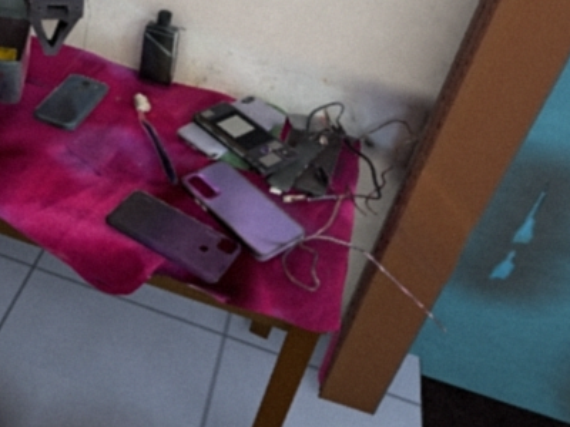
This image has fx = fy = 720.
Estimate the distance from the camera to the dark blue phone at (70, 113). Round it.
about 101 cm
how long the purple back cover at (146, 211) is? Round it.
about 16 cm
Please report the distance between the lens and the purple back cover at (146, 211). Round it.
about 88 cm
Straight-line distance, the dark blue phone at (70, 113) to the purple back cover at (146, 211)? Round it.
about 21 cm
